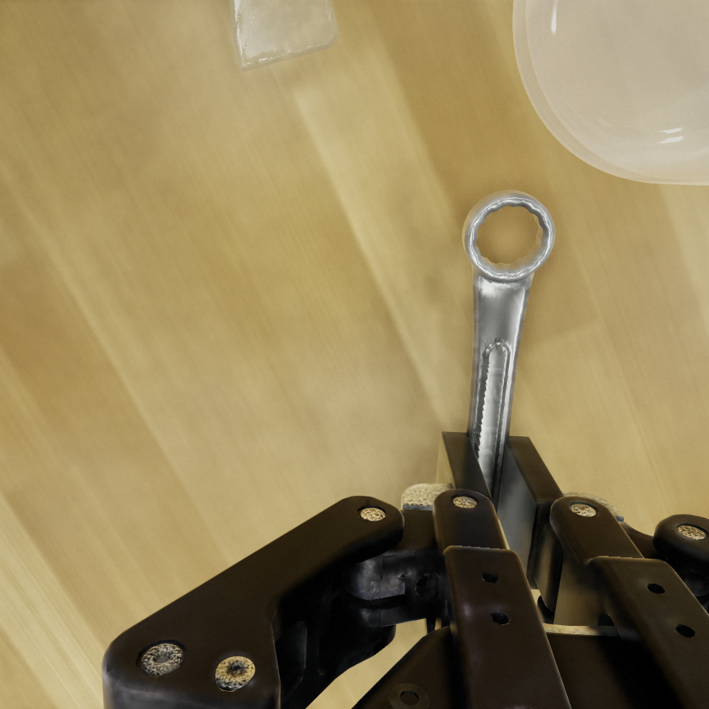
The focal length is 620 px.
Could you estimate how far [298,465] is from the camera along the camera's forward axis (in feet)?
0.629

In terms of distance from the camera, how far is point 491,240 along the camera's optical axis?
17.4 centimetres

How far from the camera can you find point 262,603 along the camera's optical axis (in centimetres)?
9.1

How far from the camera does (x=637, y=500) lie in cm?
19.4

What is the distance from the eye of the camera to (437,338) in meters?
0.181

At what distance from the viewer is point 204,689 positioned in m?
0.075

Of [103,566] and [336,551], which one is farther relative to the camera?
[103,566]

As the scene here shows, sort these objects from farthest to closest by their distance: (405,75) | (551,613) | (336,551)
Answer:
(405,75) > (551,613) > (336,551)

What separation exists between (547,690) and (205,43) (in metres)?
0.161

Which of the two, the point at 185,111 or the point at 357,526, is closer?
the point at 357,526

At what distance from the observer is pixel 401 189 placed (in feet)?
0.560

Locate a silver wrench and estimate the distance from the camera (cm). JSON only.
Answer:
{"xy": [510, 303], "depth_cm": 15.2}

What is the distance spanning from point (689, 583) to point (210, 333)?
0.132 m

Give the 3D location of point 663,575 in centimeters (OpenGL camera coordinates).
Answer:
(4.7, -3.4, -9.6)

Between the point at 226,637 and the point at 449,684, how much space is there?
3.0cm

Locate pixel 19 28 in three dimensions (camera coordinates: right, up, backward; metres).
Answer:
(-0.086, 0.084, -0.161)

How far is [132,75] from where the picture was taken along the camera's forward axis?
0.537ft

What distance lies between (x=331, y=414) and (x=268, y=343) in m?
0.028
